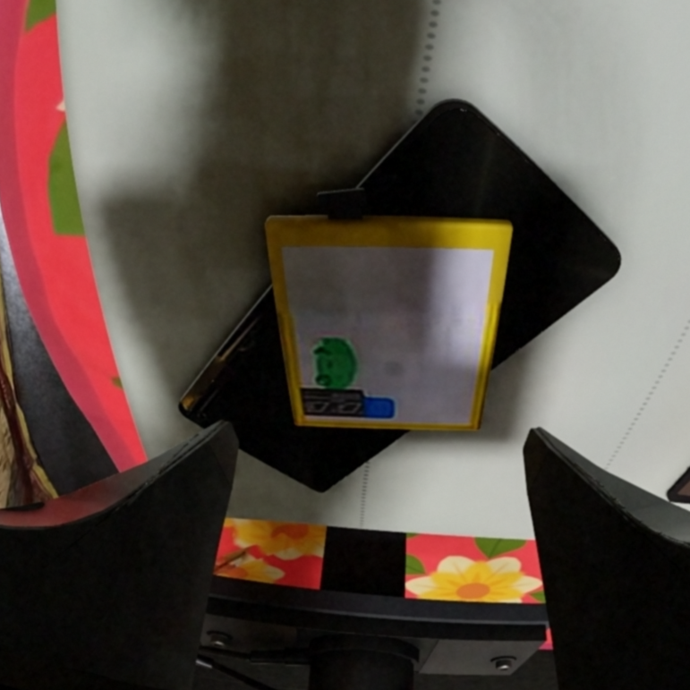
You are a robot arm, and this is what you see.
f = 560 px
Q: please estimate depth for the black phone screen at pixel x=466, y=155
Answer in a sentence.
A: The depth is 0.131 metres.
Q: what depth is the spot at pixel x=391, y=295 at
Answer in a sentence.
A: That's 0.155 metres.
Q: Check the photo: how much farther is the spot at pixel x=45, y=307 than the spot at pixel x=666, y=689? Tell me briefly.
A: Around 0.351 metres deeper.
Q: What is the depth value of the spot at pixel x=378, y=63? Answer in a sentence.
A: It's about 0.122 metres away.
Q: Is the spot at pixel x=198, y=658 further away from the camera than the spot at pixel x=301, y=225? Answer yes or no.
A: Yes.
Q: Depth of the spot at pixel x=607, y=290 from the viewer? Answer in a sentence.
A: It's 0.156 metres away.
